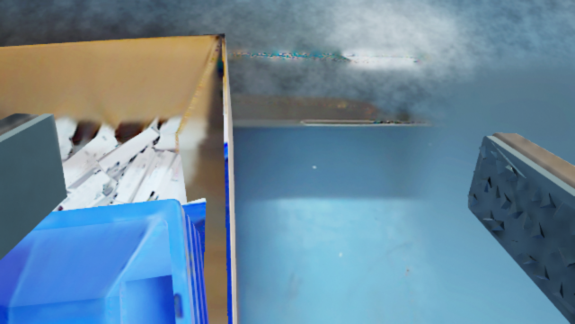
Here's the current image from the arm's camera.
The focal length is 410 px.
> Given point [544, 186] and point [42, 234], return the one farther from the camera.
point [42, 234]
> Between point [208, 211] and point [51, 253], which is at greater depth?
point [208, 211]
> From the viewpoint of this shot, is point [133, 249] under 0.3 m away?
no
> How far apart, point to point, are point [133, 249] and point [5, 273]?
roughly 0.142 m
